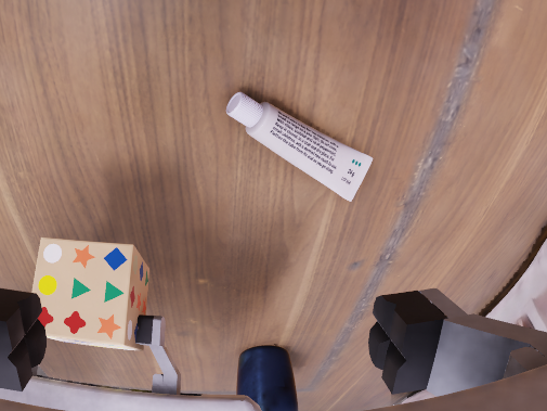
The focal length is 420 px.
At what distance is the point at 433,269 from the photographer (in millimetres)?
460

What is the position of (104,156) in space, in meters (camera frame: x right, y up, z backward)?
(-0.125, 0.034, -0.293)

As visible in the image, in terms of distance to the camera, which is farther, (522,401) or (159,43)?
(159,43)

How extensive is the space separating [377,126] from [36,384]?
0.919 feet

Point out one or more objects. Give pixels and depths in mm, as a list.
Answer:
- patterned toy cube (116, 274): 214 mm
- white toothpaste tube (347, 179): 311 mm

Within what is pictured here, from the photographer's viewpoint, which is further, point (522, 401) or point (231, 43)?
point (231, 43)

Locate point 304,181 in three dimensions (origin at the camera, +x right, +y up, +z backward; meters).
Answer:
(0.025, 0.018, -0.331)

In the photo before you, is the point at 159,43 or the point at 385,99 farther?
the point at 385,99

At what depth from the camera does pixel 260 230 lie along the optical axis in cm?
37.1

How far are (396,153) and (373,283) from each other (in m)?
0.19

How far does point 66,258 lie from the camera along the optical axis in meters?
0.21

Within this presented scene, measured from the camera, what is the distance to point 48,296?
203 mm

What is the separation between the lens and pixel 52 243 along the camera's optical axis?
21.5cm

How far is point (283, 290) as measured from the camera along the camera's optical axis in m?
0.45

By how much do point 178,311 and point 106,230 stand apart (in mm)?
159

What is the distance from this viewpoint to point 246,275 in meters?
0.42

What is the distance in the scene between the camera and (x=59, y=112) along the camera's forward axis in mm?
259

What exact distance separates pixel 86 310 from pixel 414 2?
25.9 cm
